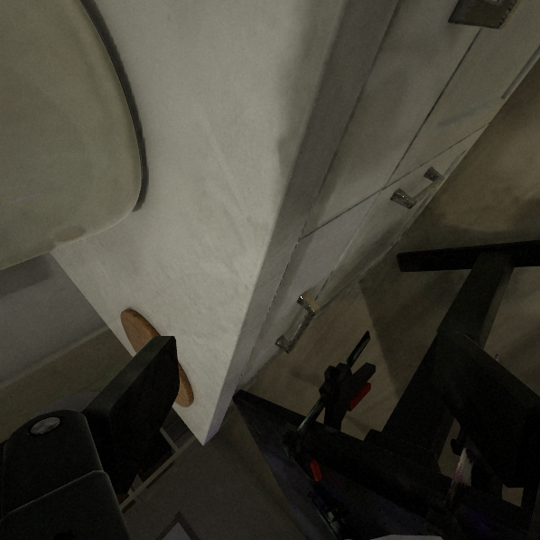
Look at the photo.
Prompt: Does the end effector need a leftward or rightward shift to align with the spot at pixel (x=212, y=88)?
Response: left

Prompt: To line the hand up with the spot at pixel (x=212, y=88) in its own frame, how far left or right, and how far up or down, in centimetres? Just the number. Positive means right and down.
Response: -4.3, -10.6

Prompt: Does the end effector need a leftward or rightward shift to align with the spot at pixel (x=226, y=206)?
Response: left

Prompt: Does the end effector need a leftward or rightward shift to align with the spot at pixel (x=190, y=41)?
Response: left

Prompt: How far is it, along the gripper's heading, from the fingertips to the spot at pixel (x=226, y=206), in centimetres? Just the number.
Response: 8.4

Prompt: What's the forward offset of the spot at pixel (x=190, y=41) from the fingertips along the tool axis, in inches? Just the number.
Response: 2.4

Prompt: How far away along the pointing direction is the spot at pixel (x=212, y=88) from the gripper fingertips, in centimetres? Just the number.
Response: 6.0

